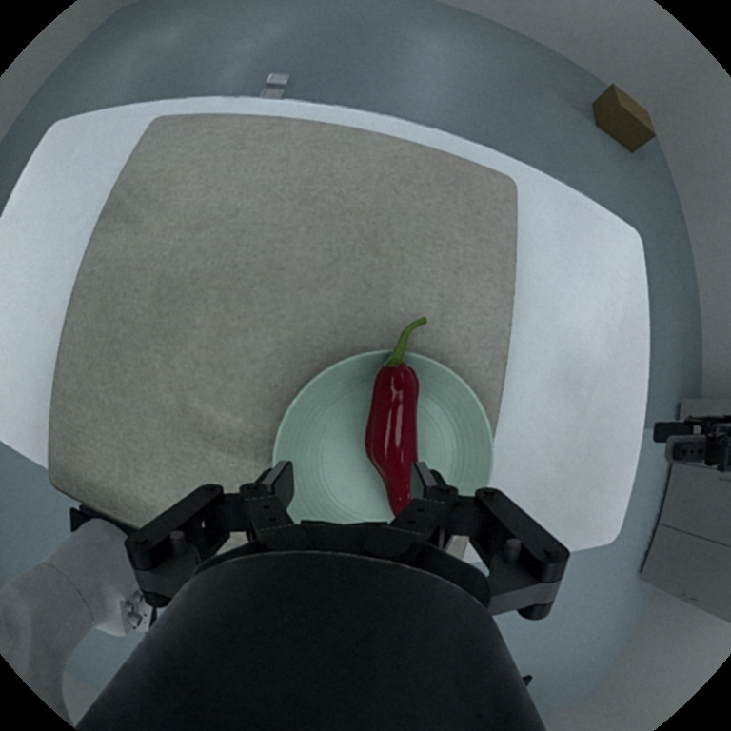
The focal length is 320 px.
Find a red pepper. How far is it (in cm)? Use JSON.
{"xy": [393, 379], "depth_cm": 24.1}
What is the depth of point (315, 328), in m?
0.289
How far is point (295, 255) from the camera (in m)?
0.291
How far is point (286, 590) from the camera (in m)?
0.036
